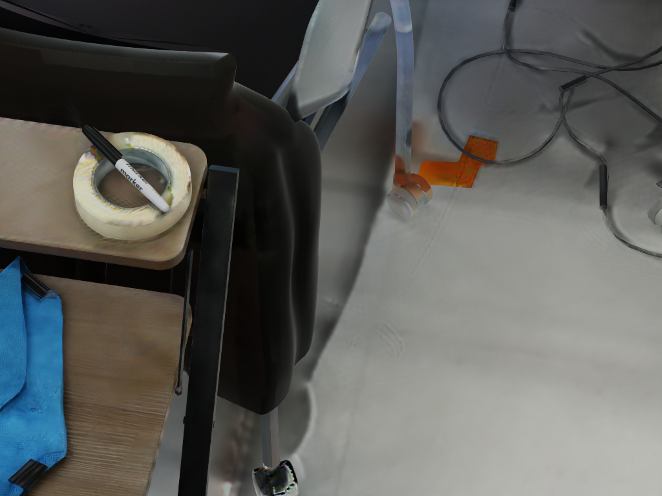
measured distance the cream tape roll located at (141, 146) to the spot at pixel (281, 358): 55 cm.
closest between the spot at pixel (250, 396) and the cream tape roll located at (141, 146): The cream tape roll located at (141, 146).
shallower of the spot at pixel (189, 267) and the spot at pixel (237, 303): The spot at pixel (189, 267).
